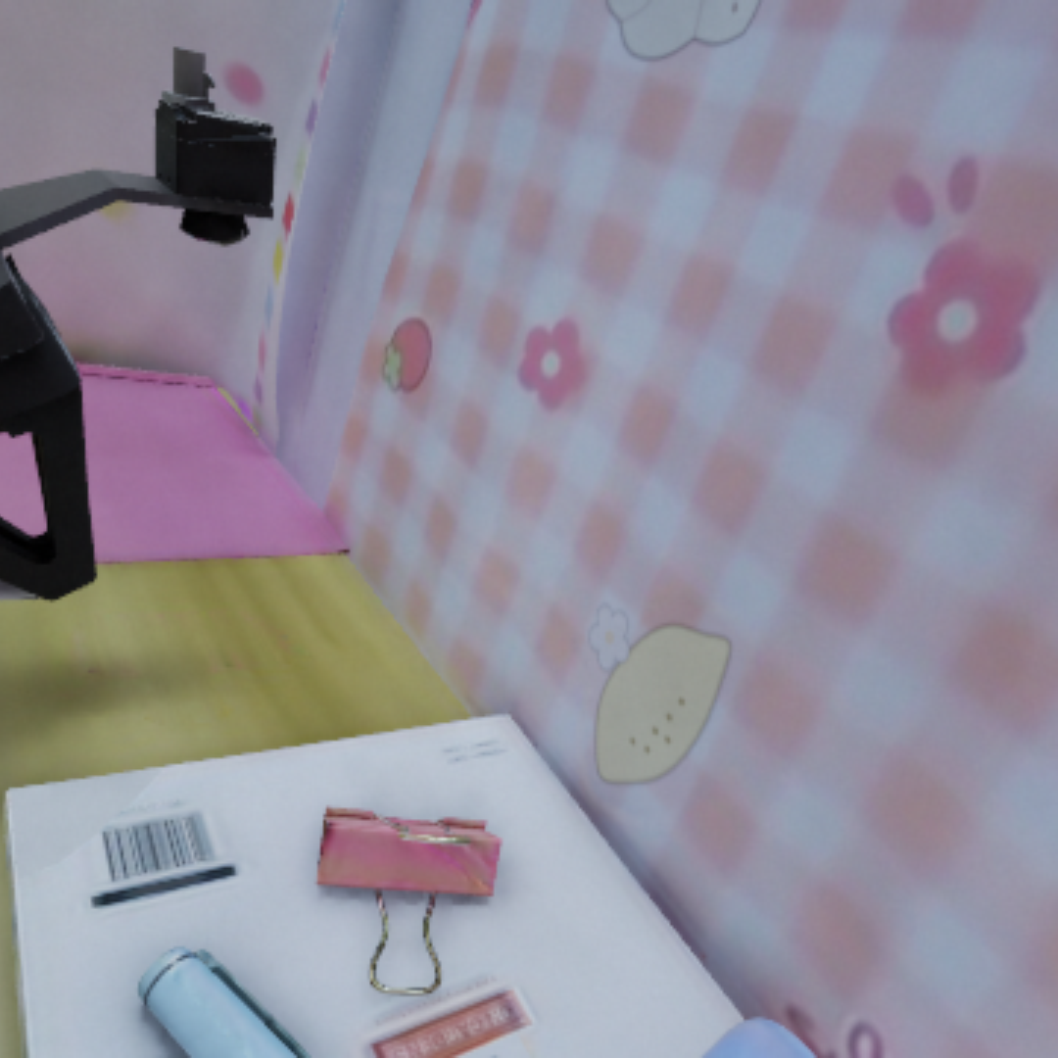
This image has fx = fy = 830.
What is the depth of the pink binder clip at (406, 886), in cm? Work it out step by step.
True span ~ 5.2 cm
Opposite edges: (397, 995), (413, 820)
Apparent span = sqrt((413 - 397)**2 + (995 - 820)**2) = 176 px
Depth = focal length * true span / apparent span = 830 * 5.2 / 176 = 24.5 cm
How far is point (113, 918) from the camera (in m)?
0.21
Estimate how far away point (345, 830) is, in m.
0.24
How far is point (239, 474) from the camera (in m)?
0.48
